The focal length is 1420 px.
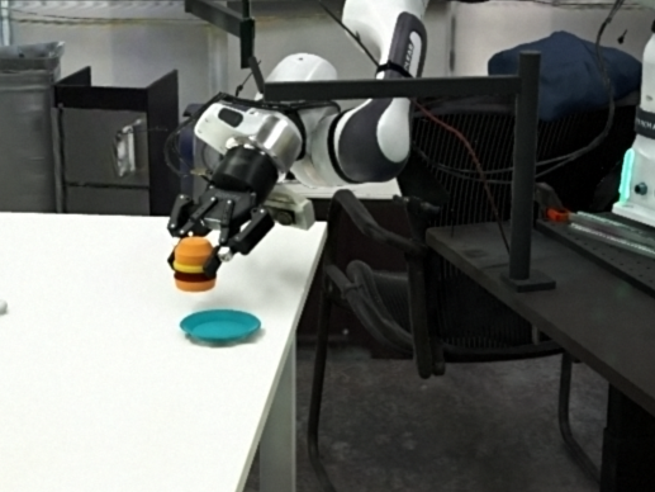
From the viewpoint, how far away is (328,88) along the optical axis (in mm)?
1693

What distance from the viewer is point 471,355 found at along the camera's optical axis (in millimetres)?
2730

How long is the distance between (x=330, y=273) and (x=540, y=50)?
0.775m

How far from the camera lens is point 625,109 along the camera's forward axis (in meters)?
2.561

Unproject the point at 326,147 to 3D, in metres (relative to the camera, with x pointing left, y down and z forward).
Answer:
(0.002, -0.128, 1.850)

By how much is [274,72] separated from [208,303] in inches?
12.54

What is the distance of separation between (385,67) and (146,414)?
0.634 m

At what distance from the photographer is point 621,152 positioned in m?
2.630

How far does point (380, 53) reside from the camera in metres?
1.954

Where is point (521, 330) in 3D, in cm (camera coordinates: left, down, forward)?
(-36.9, 16.0, 269.0)

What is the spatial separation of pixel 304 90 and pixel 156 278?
0.362 metres

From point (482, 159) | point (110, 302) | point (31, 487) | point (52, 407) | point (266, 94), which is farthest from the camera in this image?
point (482, 159)

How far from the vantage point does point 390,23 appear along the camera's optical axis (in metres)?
1.918

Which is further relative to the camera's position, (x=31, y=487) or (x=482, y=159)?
(x=482, y=159)

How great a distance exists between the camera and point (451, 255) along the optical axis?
1.990 m

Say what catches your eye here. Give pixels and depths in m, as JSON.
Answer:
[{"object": "toy burger", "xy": [199, 251], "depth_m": 1.720}, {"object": "blue dish", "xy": [208, 322], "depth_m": 1.715}]

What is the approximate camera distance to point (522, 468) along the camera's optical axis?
10.370 ft
